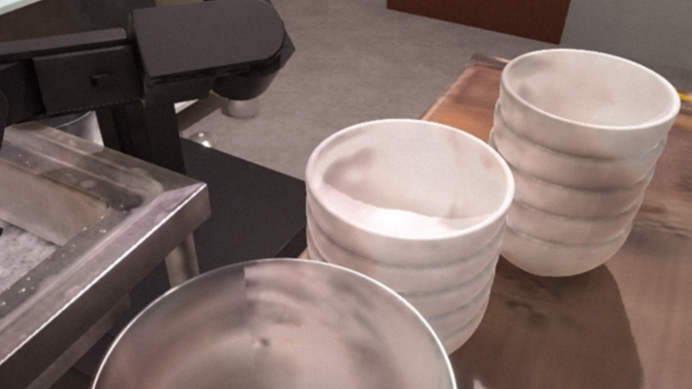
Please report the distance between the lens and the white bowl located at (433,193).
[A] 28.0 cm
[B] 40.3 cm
[B]
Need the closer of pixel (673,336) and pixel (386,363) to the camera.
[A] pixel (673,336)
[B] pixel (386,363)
[B]
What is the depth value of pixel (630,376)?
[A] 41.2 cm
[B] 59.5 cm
[A]
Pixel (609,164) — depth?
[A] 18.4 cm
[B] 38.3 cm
[B]
